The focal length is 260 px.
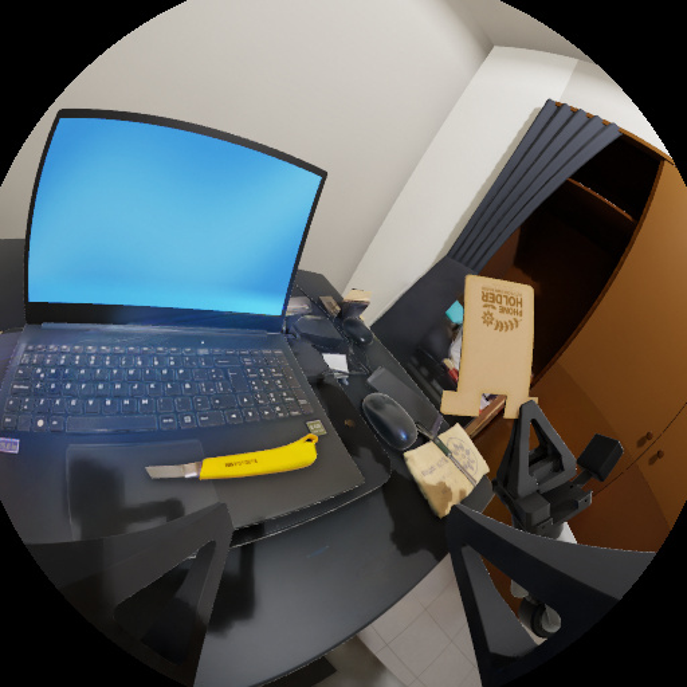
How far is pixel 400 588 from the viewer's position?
0.176 meters

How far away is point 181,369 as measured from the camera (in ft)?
0.764

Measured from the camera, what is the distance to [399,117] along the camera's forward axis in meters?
0.970

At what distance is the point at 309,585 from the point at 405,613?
1.062m

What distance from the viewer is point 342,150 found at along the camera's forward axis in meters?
1.014

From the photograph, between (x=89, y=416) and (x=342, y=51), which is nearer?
(x=89, y=416)

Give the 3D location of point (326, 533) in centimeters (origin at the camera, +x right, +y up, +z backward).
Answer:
(-1.6, -18.4, -20.5)

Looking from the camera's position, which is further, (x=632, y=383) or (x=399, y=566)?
(x=632, y=383)

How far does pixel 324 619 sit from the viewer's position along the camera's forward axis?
0.427ft

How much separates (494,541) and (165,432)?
23.2cm

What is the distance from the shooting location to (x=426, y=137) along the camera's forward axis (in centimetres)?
111.6

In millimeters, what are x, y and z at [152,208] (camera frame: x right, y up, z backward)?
(-199, 140, -193)

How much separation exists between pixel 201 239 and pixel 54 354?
20.9 cm

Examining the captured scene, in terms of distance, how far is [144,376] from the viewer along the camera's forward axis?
0.657ft

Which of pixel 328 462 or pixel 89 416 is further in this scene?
pixel 328 462

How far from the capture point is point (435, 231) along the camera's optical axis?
46.86 inches

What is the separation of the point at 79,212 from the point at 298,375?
0.326 metres

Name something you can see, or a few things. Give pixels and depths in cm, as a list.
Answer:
- yellow utility knife (209, 470): 16.5 cm
- power brick (307, 329): 42.8 cm
- dark grey computer mouse (400, 421): 34.5 cm
- cream printed pouch (444, 482): 30.5 cm
